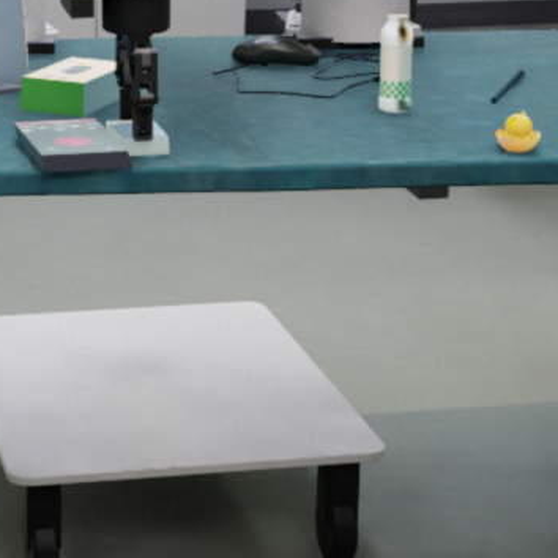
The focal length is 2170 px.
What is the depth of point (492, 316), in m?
4.19
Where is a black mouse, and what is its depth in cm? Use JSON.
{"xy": [265, 54], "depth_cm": 280.8}
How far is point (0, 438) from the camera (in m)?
3.09
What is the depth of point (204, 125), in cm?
251.5
